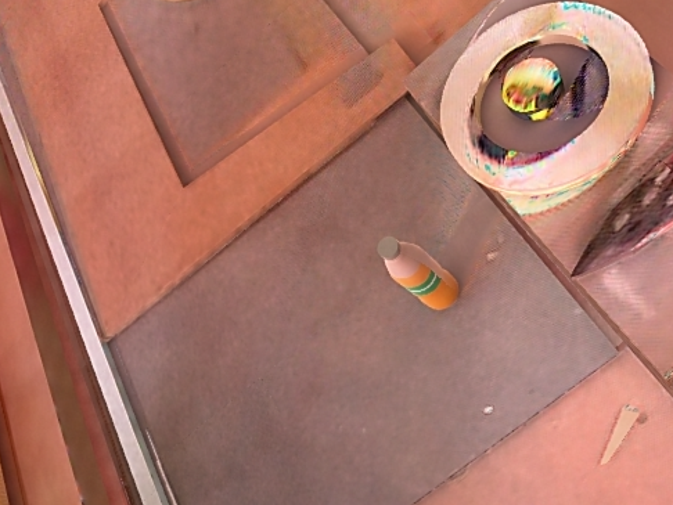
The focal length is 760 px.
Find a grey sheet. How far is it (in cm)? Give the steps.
Pixel: (269, 365)
Endpoints: (160, 482), (512, 225)
Apparent span = √((512 - 160)² + (482 - 225)²) = 436 px
True span ≈ 68.4 cm
Distance = focal length × true span / apparent span = 760 × 68.4 / 436 = 119.2 cm
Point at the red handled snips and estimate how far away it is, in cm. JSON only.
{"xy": [643, 210], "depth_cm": 81.9}
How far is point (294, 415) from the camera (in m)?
1.151
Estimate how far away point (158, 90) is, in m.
1.548
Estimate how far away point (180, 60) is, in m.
1.549
